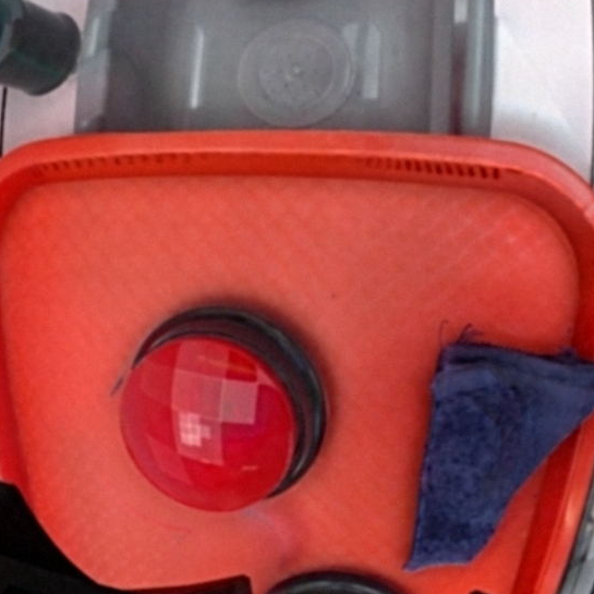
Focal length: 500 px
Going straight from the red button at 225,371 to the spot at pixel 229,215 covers 6.4 centimetres.
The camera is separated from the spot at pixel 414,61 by 23.7 centimetres.
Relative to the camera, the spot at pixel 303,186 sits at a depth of 19.3 centimetres.
